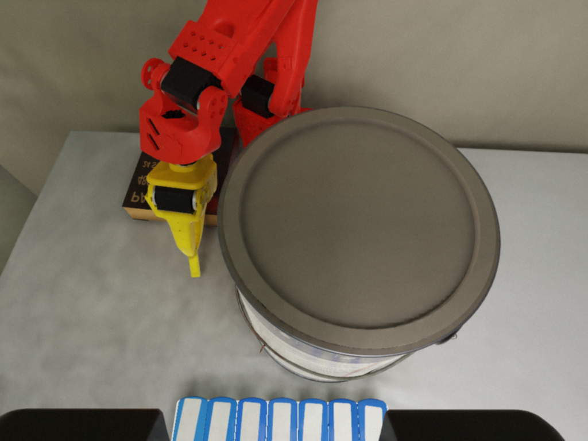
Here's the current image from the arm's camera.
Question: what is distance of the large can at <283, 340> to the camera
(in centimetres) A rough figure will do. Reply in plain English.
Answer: Its depth is about 22 cm.

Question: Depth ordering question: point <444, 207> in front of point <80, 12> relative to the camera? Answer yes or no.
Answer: Yes

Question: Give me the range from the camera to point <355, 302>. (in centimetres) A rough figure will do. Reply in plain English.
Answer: 20 cm.

